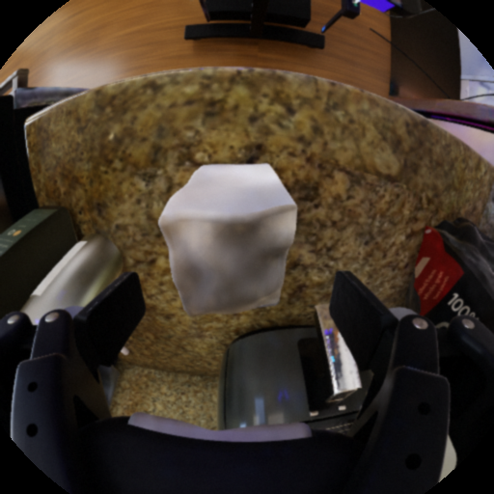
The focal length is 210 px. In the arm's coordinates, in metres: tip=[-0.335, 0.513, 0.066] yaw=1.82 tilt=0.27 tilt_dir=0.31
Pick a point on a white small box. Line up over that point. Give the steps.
White small box: at (223, 245)
Spot straight below the gripper: (237, 258)
Error right in the image ≈ -0.007 m
Error up in the image ≈ 0.010 m
Image right, in the arm's axes = (cos(yaw), sin(yaw)) = (cos(1.82), sin(1.82)) = (-0.247, 0.969)
Image up, in the arm's axes = (-sin(yaw), cos(yaw)) = (-0.969, -0.247)
Move = error right × image right + error up × image up = -0.007 × (-0.247, 0.969) + 0.010 × (-0.969, -0.247) = (-0.008, -0.009) m
Target = tip + move = (-0.335, 0.513) + (-0.008, -0.009) = (-0.343, 0.504) m
Distance to move = √((-0.008)² + (-0.009)²) = 0.012 m
Lined up already (within 0.02 m)? 0.012 < 0.02, so yes
